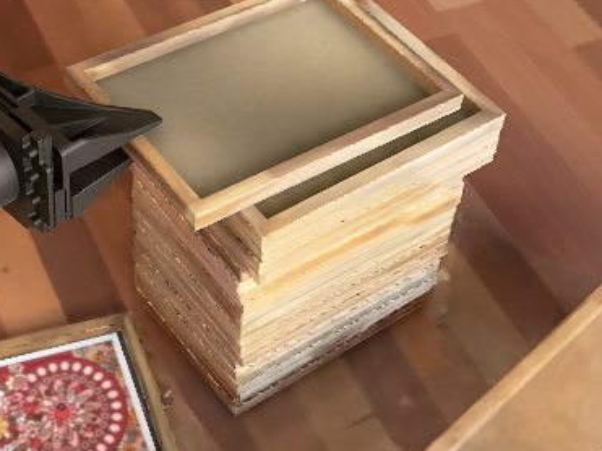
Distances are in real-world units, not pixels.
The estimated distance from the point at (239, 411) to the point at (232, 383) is five centimetres.
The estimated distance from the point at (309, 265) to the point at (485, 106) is eighteen centimetres.
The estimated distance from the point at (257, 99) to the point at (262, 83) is two centimetres.
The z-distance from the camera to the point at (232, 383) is ninety-seven centimetres.
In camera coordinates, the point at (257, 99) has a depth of eighty centimetres.
